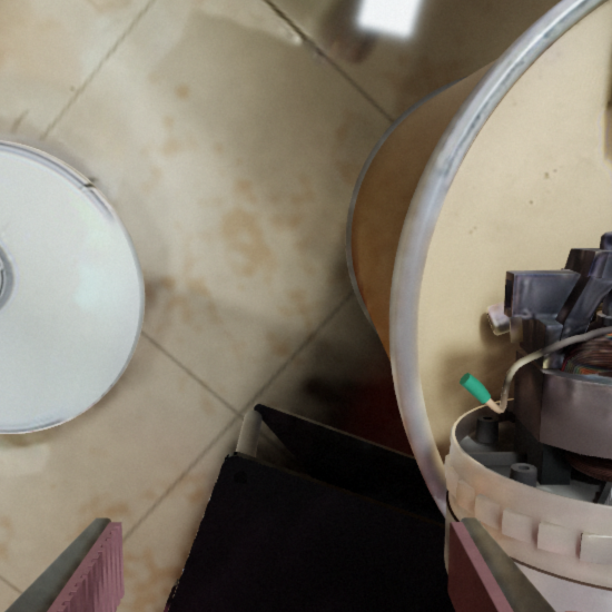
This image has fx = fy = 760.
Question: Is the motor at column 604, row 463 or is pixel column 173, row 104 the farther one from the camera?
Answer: Pixel column 173, row 104

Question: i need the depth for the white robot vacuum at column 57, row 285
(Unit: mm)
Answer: About 890 mm

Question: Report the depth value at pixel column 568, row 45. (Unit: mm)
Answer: About 367 mm

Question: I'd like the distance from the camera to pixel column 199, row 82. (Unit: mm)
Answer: About 932 mm

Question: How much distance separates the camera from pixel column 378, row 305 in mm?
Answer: About 588 mm

